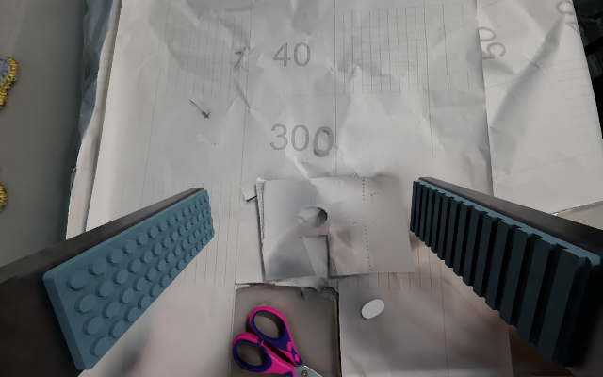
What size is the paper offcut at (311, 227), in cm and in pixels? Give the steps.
Physical span ≈ 14.5 cm
Edges: (261, 230), (405, 222)
Span in pixels = √((405 - 261)² + (230 - 222)²) = 144 px
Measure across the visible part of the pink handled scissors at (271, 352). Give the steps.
Physical span ≈ 4.9 cm
Edges: (244, 370), (291, 340)
Span in pixels = √((291 - 244)² + (370 - 340)²) = 56 px
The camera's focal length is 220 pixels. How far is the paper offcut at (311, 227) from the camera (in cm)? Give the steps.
Distance = focal length × physical span / span in pixels = 220 × 14.5 / 144 = 22.2 cm
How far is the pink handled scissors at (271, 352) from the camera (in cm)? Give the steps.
Distance = focal length × physical span / span in pixels = 220 × 4.9 / 56 = 19.2 cm
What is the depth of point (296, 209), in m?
0.227
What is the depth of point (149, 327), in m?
0.211
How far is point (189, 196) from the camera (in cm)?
8.5
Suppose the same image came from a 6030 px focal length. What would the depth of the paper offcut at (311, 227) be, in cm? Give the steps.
Distance = focal length × physical span / span in pixels = 6030 × 14.5 / 144 = 607.2 cm
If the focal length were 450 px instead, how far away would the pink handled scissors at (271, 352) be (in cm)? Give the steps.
Distance = focal length × physical span / span in pixels = 450 × 4.9 / 56 = 39.4 cm
